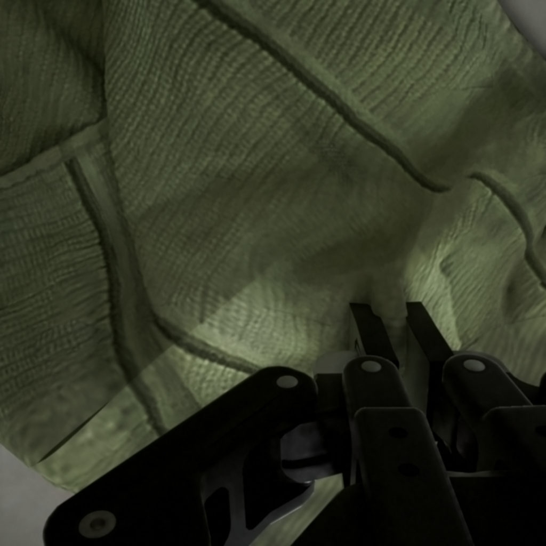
### Estimate the distance between the camera and pixel x=75, y=201. Answer in a sentence.
In camera coordinates, pixel x=75, y=201 has a depth of 18.4 centimetres.

### Which is nearer to the camera, would you say: pixel x=443, y=120 or pixel x=288, y=404? Answer in a sentence.
Between pixel x=288, y=404 and pixel x=443, y=120, the nearer to the camera turns out to be pixel x=288, y=404.

### Compute the norm of the vector from pixel x=348, y=68 to pixel x=65, y=114. Answer in a sentence.
Between pixel x=348, y=68 and pixel x=65, y=114, the distance is 9.1 centimetres.

### Tell me the distance from the camera to pixel x=93, y=84. Answer in a sentence.
From the viewpoint of this photo, pixel x=93, y=84 is 18.3 centimetres away.

### Looking at this photo, what's the depth of pixel x=65, y=114? Answer in a sentence.
Pixel x=65, y=114 has a depth from the camera of 18.5 centimetres.

